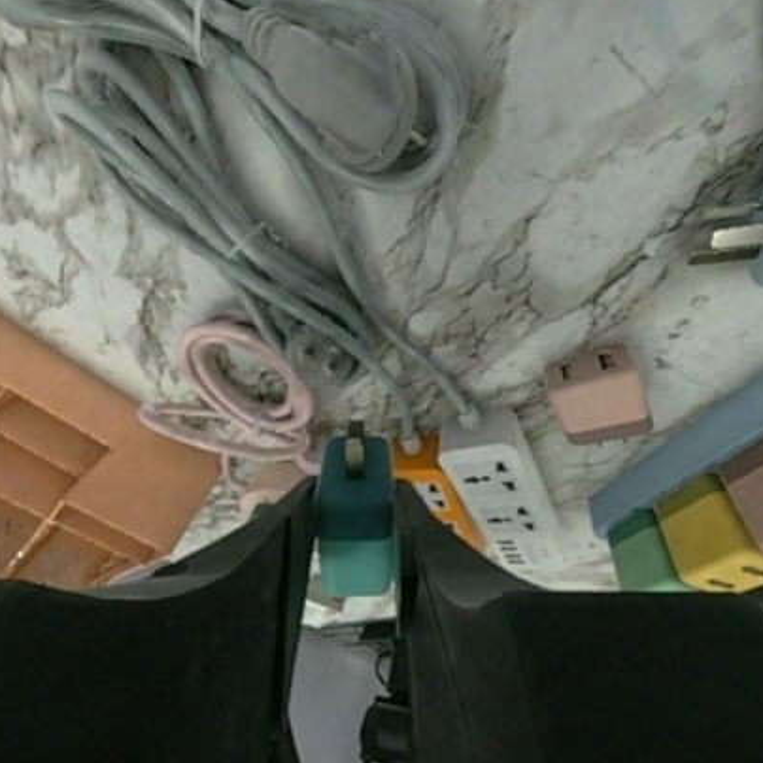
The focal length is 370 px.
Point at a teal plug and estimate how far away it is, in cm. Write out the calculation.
Position in the image: (354, 552)
Edges: (354, 417), (354, 596)
Size in pixels = 596 − 417 = 179 px
Real size ≈ 6.4 cm
Distance = focal length × real size / size in pixels = 370 × 6.4 / 179 = 13.2 cm
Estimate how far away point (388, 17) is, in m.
0.114
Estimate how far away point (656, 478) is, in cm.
21.9
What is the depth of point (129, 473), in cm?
28.7
